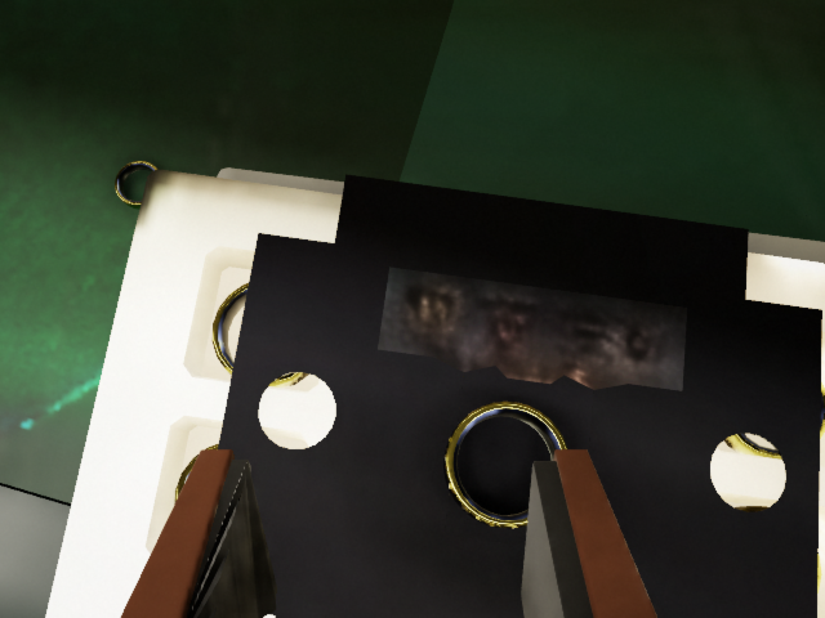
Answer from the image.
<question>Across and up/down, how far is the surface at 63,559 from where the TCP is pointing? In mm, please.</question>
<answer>64 left / 35 down</answer>
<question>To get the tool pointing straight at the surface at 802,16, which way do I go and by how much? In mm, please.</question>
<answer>209 right / 7 up</answer>
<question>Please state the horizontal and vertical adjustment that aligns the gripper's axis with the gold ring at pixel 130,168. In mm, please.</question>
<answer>138 left / 55 down</answer>
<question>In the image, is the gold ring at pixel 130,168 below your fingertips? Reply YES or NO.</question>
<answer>NO</answer>
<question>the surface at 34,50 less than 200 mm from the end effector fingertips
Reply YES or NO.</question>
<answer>NO</answer>
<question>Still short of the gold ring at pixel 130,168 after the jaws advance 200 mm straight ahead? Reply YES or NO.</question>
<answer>YES</answer>
